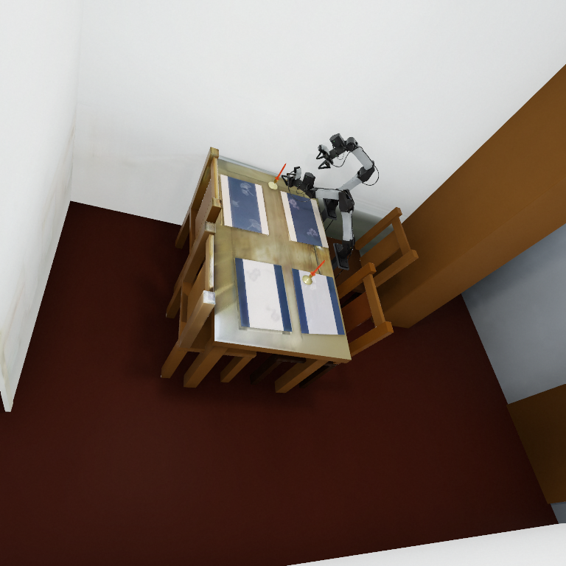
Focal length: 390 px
**Question:** closest to cam between the blue placemat located at (242, 205) and the white placemat located at (270, 306)?
**Answer:** white placemat

**Question:** Depth reading at the point at (301, 329), in m? Just the number.
**Answer:** 2.14

**Question:** Depth to the point at (98, 357), please. (in m) Just the number.
**Answer:** 2.32

**Question:** How far does the point at (289, 354) lie from the point of view of this shot, in m? Just the number.
**Answer:** 2.06

**Question:** How much further from the camera does the point at (115, 275) appear to be than the point at (231, 486), in m? Just the number.
**Answer:** 0.40

**Question:** How far is the point at (301, 329) to the blue placemat located at (242, 205), in m? Just the number.
**Answer:** 0.91

**Question:** What depth would a depth sensor at the camera report for the point at (155, 371), in m? Just the number.
**Answer:** 2.43

**Question:** Say the depth of the point at (298, 263). (in m) Just the number.
**Answer:** 2.43

